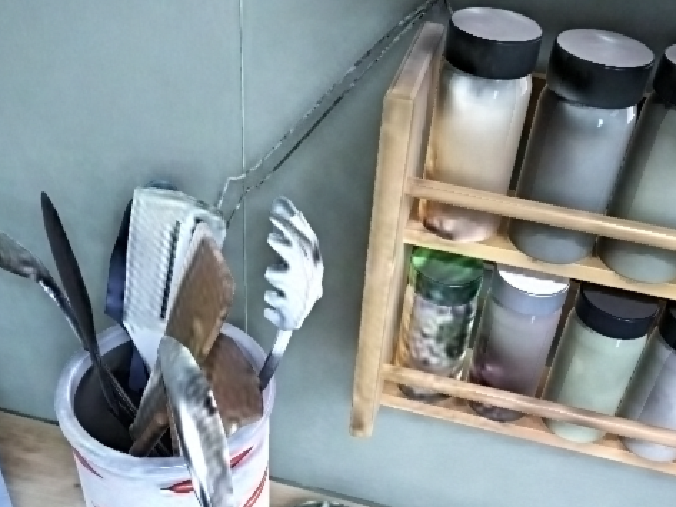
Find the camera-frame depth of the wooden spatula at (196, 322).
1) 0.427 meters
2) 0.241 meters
1
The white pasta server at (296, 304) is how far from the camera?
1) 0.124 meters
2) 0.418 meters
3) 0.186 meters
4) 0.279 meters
2
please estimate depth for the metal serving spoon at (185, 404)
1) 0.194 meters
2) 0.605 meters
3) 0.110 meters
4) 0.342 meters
4
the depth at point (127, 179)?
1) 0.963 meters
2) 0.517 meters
2
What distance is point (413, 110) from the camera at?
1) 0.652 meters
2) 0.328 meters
2
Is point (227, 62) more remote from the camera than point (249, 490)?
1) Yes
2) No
2
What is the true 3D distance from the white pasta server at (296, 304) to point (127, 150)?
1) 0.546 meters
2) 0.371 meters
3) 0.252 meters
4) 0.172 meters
4
